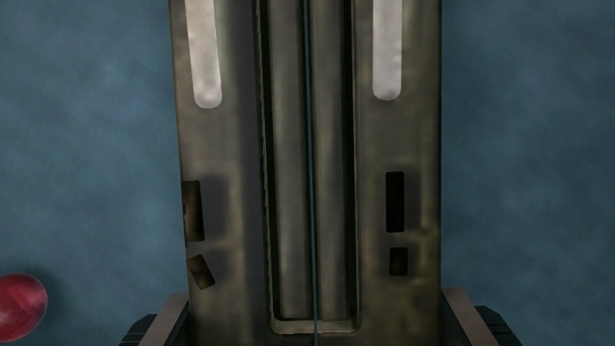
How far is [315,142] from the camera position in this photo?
131 millimetres

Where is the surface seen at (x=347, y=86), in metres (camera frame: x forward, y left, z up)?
(0.136, -0.009, 0.019)

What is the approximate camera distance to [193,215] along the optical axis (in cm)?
13.3

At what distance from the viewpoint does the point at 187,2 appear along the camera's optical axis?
124 mm

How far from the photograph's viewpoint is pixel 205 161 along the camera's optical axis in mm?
131

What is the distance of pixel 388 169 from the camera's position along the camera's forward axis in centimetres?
13.1

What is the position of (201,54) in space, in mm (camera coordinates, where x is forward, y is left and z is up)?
(126, 22, 24)

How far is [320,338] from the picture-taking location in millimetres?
137

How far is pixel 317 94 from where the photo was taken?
0.129 meters

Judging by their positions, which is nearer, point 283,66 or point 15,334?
point 283,66

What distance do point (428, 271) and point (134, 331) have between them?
0.066 m

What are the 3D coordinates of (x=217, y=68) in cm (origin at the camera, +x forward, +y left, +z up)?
(12.7, 1.8, 2.1)

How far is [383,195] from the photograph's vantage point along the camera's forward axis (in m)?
0.132

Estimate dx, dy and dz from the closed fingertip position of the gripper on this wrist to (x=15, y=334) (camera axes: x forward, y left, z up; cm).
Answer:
(0.8, 7.6, -0.2)

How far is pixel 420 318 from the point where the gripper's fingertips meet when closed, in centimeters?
2.7

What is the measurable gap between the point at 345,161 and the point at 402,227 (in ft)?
0.061

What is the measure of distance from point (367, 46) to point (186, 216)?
2.04 inches

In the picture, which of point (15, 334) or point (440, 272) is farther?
point (15, 334)

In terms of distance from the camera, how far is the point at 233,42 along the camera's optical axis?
12.6cm

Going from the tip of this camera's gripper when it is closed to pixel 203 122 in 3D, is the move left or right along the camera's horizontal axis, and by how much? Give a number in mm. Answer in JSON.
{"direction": "left", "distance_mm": 24}

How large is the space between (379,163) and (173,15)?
0.052m

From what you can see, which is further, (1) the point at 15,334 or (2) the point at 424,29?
(1) the point at 15,334

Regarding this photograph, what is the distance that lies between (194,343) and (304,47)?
0.069 meters
